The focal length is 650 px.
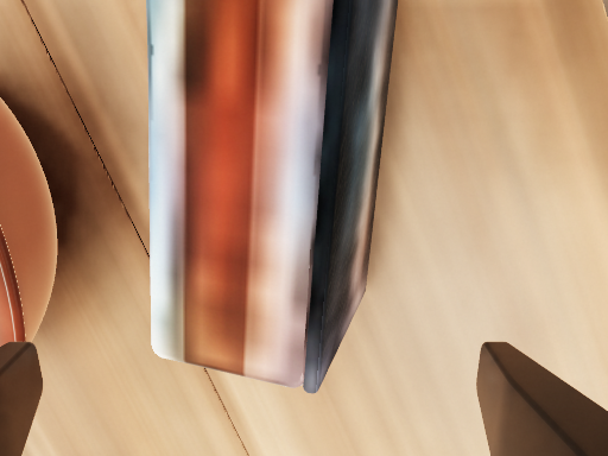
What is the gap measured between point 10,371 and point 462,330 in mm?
121

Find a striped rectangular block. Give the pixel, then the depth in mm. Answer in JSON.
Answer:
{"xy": [286, 76], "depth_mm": 117}

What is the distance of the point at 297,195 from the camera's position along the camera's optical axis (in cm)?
12.5

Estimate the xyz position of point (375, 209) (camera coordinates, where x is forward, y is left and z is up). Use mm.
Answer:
(178, -20, 5)

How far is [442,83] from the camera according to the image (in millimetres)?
162

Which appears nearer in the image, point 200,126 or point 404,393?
point 200,126

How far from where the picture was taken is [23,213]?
0.546 feet

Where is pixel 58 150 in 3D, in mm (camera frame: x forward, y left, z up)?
(201, 76, 24)

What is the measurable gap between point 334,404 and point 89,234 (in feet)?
0.310

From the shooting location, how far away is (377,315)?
189 millimetres

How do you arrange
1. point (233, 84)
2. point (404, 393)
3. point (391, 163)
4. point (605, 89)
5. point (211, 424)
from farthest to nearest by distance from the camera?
point (211, 424)
point (404, 393)
point (391, 163)
point (605, 89)
point (233, 84)

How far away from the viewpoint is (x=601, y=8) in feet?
0.480

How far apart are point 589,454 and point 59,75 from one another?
0.172 metres

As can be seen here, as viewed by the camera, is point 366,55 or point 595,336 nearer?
point 366,55

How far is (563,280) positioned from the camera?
0.557 ft

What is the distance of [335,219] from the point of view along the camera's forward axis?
127 mm

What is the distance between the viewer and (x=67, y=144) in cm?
19.9

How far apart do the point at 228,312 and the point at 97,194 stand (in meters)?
0.085
